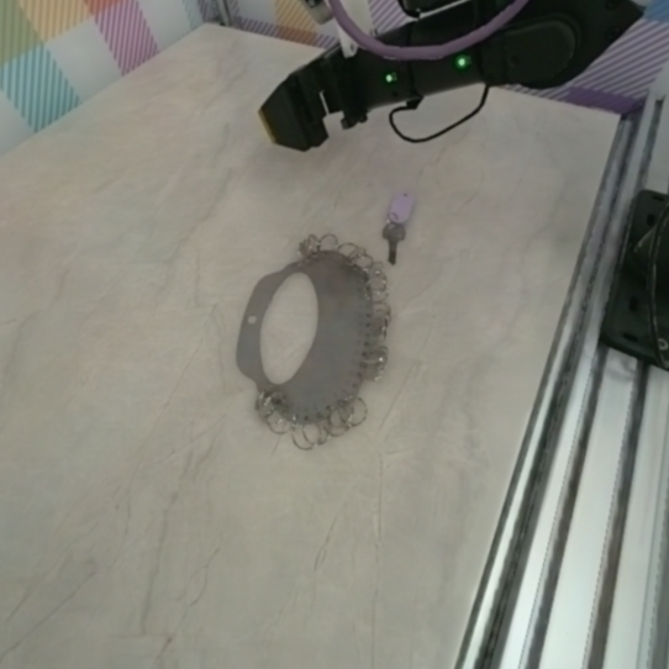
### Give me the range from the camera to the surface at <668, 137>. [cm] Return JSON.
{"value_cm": 43.1}

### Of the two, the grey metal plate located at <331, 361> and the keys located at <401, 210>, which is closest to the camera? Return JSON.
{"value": "grey metal plate"}

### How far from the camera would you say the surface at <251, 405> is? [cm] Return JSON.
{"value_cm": 30.3}

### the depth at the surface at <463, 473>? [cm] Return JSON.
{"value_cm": 28.0}

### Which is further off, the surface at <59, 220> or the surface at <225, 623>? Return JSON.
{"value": "surface at <59, 220>"}

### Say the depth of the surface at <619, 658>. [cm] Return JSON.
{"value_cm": 23.9}

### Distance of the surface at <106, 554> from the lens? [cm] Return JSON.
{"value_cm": 26.2}

